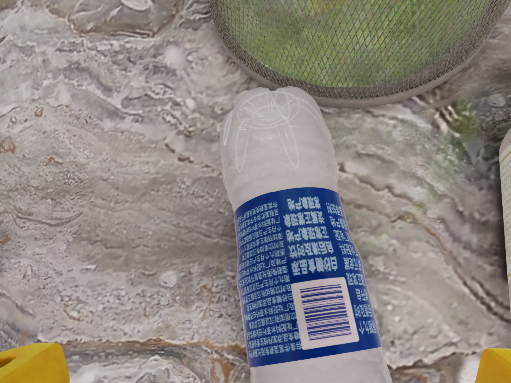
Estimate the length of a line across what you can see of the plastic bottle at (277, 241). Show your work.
Real size ≈ 5.6 cm
Edges: (237, 247), (349, 231)
Size in the image = √((349 − 237)² + (247 − 231)²) = 113 px
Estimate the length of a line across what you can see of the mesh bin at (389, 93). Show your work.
Real size ≈ 16.4 cm
Edges: (228, 54), (476, 54)
Size in the image = 476 − 228 = 248 px
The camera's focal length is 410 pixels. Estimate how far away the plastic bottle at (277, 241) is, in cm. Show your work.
Distance from the camera = focal length × real size ÷ size in the image = 410 × 5.6 ÷ 113 = 20.3 cm
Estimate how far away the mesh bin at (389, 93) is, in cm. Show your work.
Distance from the camera = focal length × real size ÷ size in the image = 410 × 16.4 ÷ 248 = 27.1 cm
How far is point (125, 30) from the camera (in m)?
0.333
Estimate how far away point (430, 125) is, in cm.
26.8
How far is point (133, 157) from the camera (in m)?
0.287
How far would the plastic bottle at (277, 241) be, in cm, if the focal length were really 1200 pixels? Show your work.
Distance from the camera = focal length × real size ÷ size in the image = 1200 × 5.6 ÷ 113 = 59.5 cm
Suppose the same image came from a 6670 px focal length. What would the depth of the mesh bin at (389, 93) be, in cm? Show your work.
Distance from the camera = focal length × real size ÷ size in the image = 6670 × 16.4 ÷ 248 = 441.1 cm
